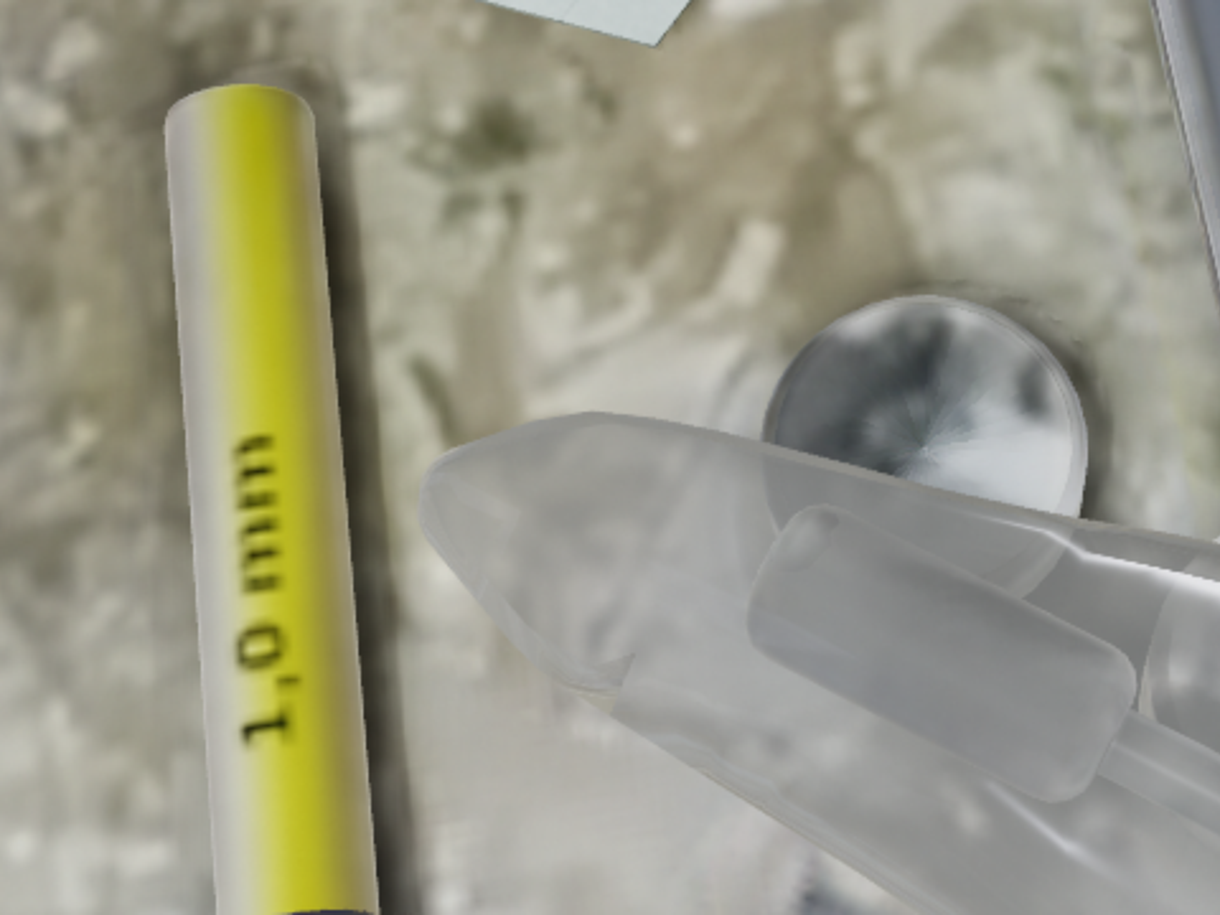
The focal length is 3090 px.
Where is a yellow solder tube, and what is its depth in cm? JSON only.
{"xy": [242, 207], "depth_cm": 28.8}
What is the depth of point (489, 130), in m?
0.30
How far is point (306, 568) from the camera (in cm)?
27.8
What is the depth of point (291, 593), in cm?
27.7
